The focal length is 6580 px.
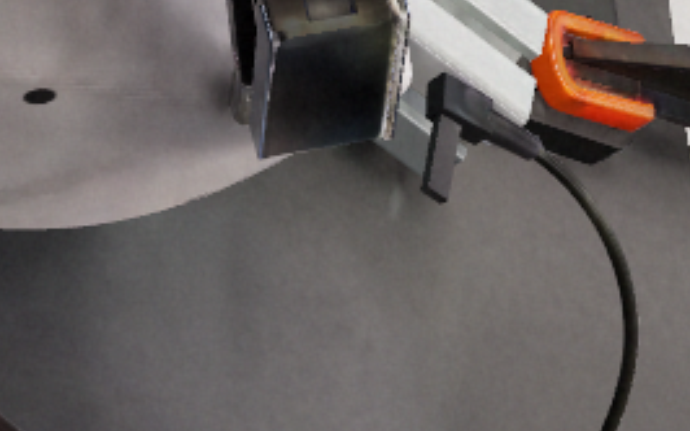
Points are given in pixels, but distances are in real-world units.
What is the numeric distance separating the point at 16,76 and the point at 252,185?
26.0cm

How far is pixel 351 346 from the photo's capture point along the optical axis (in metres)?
1.72

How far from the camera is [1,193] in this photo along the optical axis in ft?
5.00

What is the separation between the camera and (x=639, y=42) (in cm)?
180.9

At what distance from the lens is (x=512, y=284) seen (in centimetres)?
178.1

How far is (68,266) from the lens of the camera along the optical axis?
1660 mm

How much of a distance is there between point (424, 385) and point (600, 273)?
0.09 m

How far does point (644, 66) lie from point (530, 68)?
0.03 metres

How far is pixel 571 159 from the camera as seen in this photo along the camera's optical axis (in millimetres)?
1821

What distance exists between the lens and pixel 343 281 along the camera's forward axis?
1732 mm

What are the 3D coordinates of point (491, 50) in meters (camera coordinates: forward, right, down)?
(1.730, 0.038, -0.043)

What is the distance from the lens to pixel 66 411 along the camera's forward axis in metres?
1.64

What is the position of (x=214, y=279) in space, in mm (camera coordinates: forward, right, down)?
(1697, -34, 16)

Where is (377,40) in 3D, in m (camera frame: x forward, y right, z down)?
(1.411, 0.007, -0.038)

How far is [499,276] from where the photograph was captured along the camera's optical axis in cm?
177.8

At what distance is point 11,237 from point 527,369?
183mm
